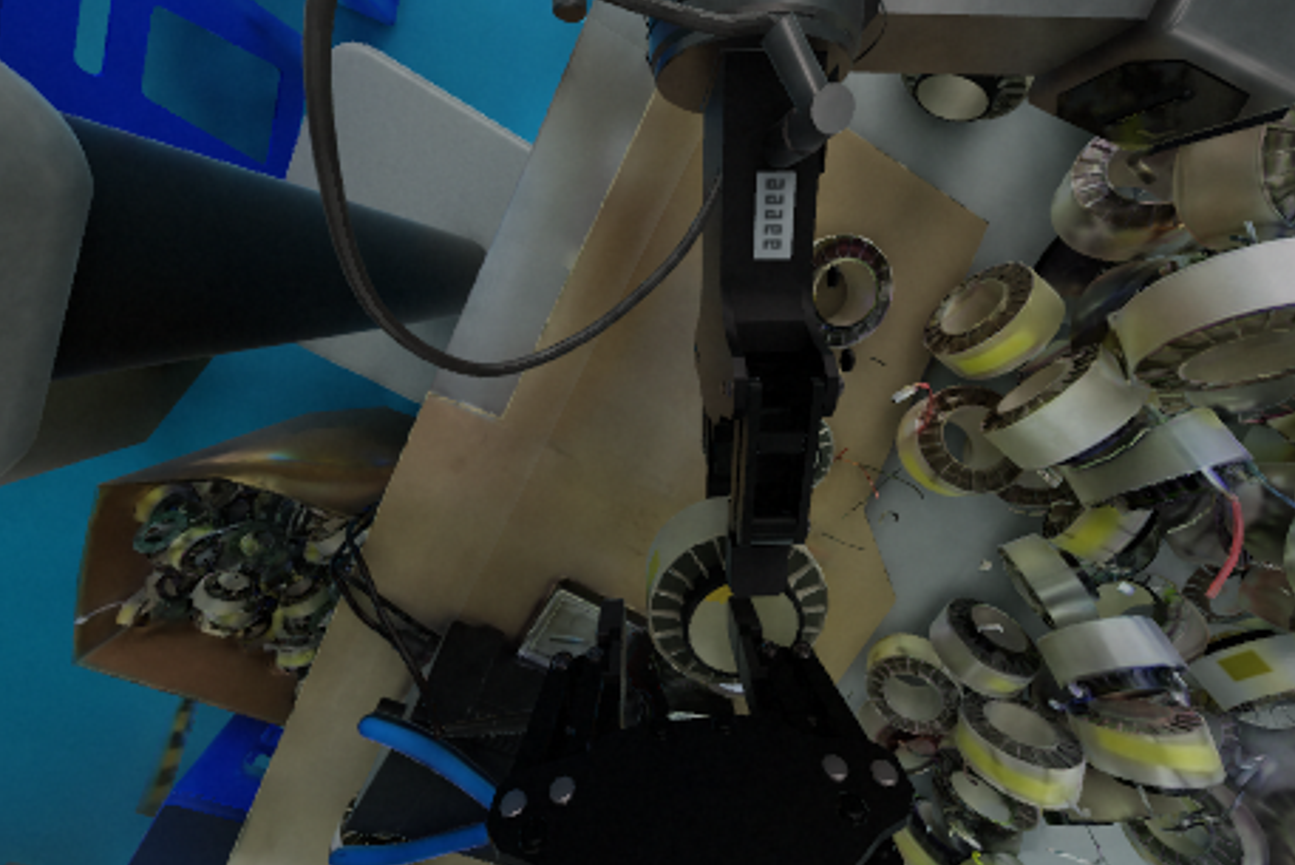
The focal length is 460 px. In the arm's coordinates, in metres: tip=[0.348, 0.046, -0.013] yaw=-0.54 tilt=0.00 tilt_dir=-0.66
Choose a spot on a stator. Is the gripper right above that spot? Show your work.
Stator: at (1253, 676)
Going straight down, the gripper lands at: (672, 578)
Offset right in the image ≈ 0.384 m
Offset up in the image ≈ -0.131 m
Image right, in the arm's axes = (cos(yaw), sin(yaw)) = (cos(-0.54), sin(-0.54)) = (0.858, -0.514)
Image up, in the arm's axes = (-sin(yaw), cos(yaw)) = (0.514, 0.858)
Move = offset right × image right + offset up × image up = 0.384 × (0.858, -0.514) + (-0.131) × (0.514, 0.858) = (0.262, -0.310) m
Target = tip + move = (0.348, 0.046) + (0.262, -0.310) = (0.610, -0.264) m
Distance to move = √(0.262² + (-0.310)²) = 0.406 m
Lined up (within 0.02 m)? 0.406 ≥ 0.02, so no
